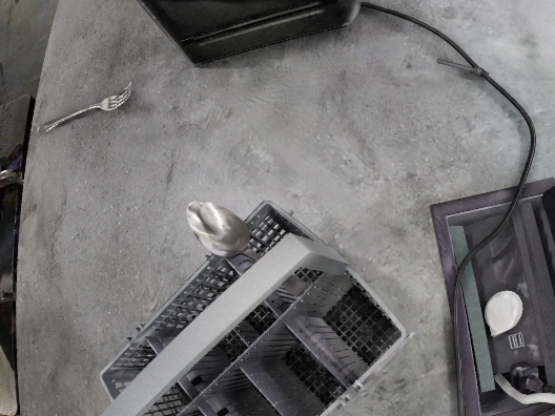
Operator: How far away does the black power cord near 481,73 sit from the point where this was shot (m)? A rough figure will do. Format: JSON
Robot: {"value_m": 0.43}
Operator: Compute the depth of the grey cutlery basket near 209,411 in camera coordinates. (in m) A rough figure will do. Format: JSON
Robot: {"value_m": 0.33}
Operator: Depth estimate for the spot at pixel 287,374, please. (in m) A rough figure will do. Format: JSON
Robot: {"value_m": 0.39}
Operator: what's the real distance the spot at pixel 239,66 to the spoon near 217,233
(in m) A rough figure will do. Format: JSON
Robot: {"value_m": 0.29}
Operator: What's the length of the vector from the black power cord near 481,73 to the grey cutlery basket near 209,411 (m)? A rough figure will do. Format: JSON
Robot: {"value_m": 0.43}
Operator: Which of these is closer to the viewer: the spoon near 217,233 or the spot at pixel 271,2? Format: JSON
Robot: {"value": "spoon near 217,233"}
Operator: How far off is the spot at pixel 208,122 from whoever took this picture (m)? A rough figure will do. Format: JSON
Robot: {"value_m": 0.53}
